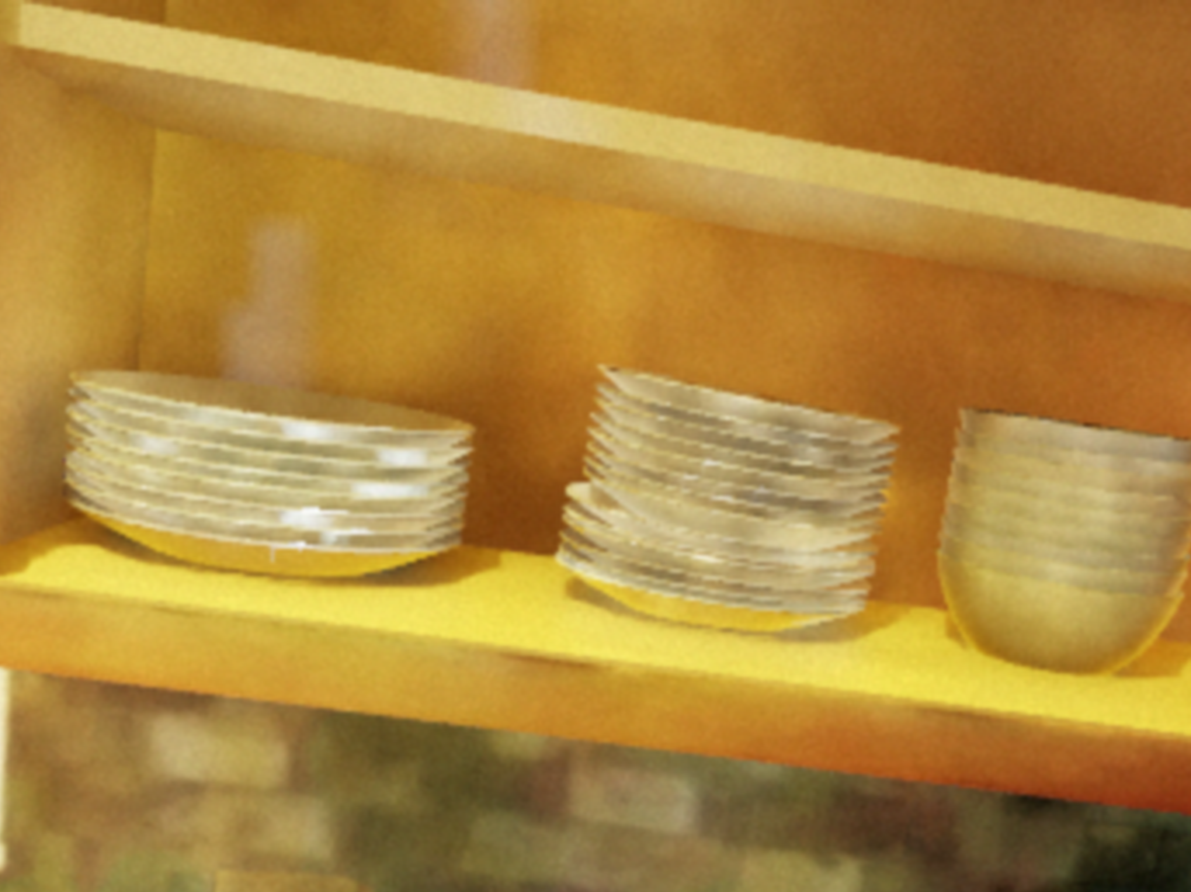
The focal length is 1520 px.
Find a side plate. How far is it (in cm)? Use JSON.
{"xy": [692, 449], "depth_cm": 85.2}
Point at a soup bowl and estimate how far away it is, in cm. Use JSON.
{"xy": [1130, 518], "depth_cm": 88.2}
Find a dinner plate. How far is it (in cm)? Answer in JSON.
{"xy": [272, 498], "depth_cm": 80.6}
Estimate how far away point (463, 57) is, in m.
1.006
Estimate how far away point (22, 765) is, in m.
1.071
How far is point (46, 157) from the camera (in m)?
0.807
